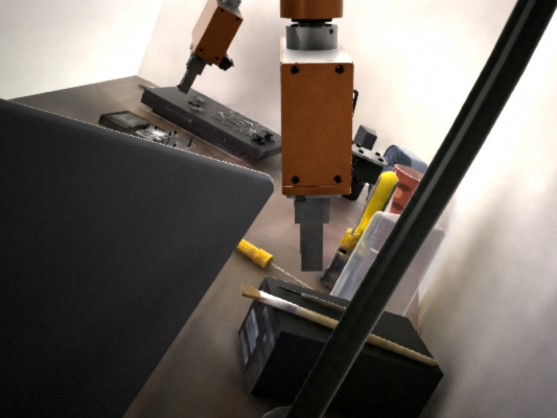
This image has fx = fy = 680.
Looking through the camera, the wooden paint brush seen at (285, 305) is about 0.54 m away.
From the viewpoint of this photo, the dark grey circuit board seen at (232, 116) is 1.22 m away.
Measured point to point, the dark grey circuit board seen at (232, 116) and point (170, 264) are 0.98 m apart.
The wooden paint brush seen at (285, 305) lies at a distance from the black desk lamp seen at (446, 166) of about 0.34 m.
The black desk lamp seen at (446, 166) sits 0.22 m from the camera.
